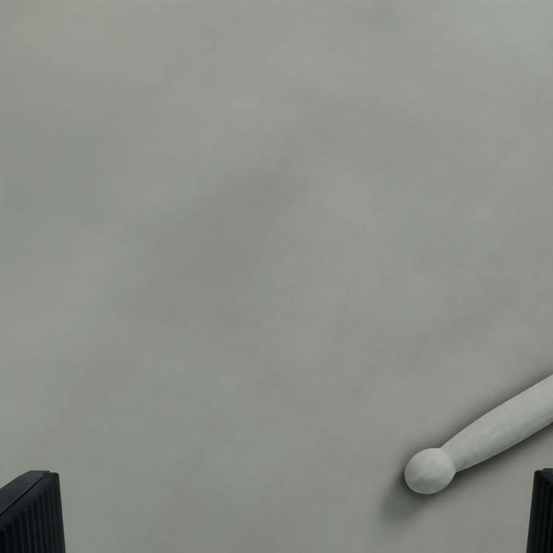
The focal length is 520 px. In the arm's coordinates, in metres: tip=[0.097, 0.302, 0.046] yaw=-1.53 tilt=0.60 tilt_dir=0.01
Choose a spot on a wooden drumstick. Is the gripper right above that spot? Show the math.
Wooden drumstick: pixel (422, 469)
Spot straight below the gripper: (282, 498)
Gap right in the picture: about 0.048 m
Gap up in the picture: about 0.010 m
Picture right, in the arm's axes = (cos(yaw), sin(yaw)) = (cos(-1.53), sin(-1.53)) = (0.041, -0.999)
Picture up, in the arm's axes = (-sin(yaw), cos(yaw)) = (0.999, 0.041)
Move = gap right * picture right + gap up * picture up = 0.048 * (0.041, -0.999) + 0.010 * (0.999, 0.041) = (0.012, -0.048) m
Goal = tip + move = (0.097, 0.302) + (0.012, -0.048) = (0.109, 0.254) m
Distance to move = sqrt(0.012^2 + (-0.048)^2) = 0.049 m
Lined up (within 0.02 m)? 0.049 >= 0.02, so no
